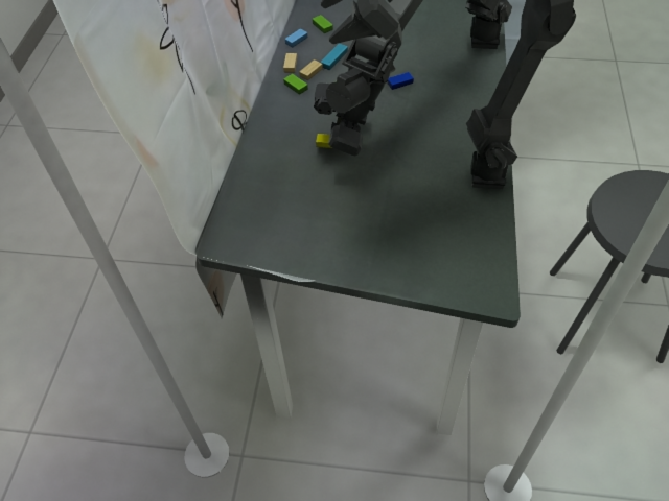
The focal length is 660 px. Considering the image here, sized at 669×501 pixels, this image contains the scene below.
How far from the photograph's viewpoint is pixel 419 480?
1.706 m

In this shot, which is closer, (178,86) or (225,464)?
(178,86)

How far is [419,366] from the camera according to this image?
1.902 m

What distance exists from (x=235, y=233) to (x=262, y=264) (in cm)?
9.6

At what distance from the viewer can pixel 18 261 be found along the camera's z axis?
2183 mm

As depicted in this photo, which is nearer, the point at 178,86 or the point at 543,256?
the point at 178,86

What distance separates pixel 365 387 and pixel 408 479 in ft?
0.920

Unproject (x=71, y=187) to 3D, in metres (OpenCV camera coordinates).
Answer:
(-0.365, -0.088, 0.913)

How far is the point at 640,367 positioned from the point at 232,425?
1166 millimetres

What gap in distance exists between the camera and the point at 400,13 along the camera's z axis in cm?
118.1

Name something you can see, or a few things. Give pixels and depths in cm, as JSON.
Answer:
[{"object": "long blue block", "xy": [328, 60], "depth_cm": 156.3}]

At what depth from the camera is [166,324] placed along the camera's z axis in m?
2.018

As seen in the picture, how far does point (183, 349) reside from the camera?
1.963 metres

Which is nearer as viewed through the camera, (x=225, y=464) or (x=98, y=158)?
(x=225, y=464)

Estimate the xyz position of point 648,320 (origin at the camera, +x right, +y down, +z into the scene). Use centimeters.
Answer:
(94.1, 21.1, 196.9)

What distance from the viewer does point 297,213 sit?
1.297 m

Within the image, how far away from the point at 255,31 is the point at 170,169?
56.5 cm

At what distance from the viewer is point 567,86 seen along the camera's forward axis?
2629 mm
